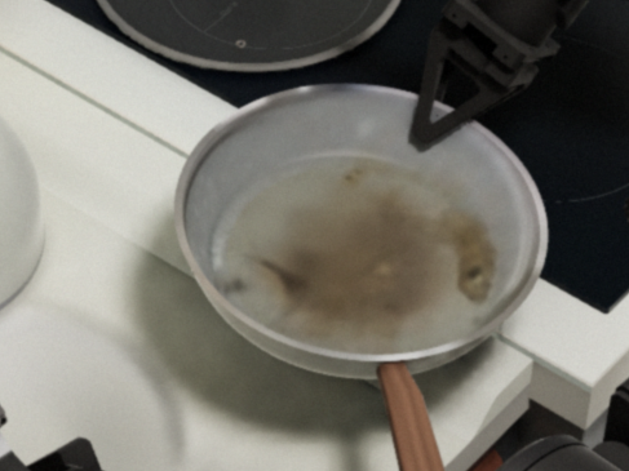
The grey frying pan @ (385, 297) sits 6.4 feet from the camera.
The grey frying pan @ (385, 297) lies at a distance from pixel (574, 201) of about 0.7 feet.
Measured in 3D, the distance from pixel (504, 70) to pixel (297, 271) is 0.6 feet.
